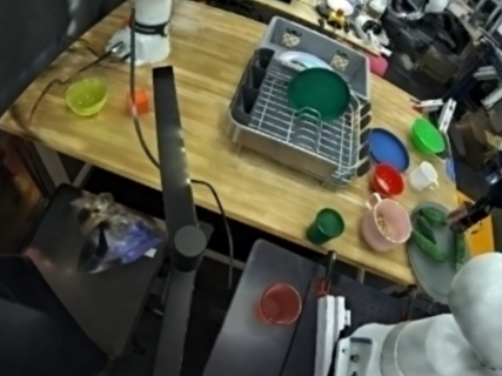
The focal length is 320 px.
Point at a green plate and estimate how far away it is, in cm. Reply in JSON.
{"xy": [302, 87], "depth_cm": 83.3}
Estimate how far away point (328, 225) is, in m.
0.77
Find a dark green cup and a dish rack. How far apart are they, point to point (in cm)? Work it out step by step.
Dark green cup: at (330, 221), depth ~ 75.6 cm
Dish rack: at (334, 154), depth ~ 88.1 cm
Difference in the image plane ~ 20.4 cm
Depth difference = 88.1 - 75.6 = 12.5 cm
Distance = sqrt(difference in the image plane**2 + depth difference**2) = sqrt(20.4**2 + 12.5**2) = 23.9 cm
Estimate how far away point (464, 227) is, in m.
0.72
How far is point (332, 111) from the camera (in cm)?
86.8
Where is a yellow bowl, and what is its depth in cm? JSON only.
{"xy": [91, 95], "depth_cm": 81.1}
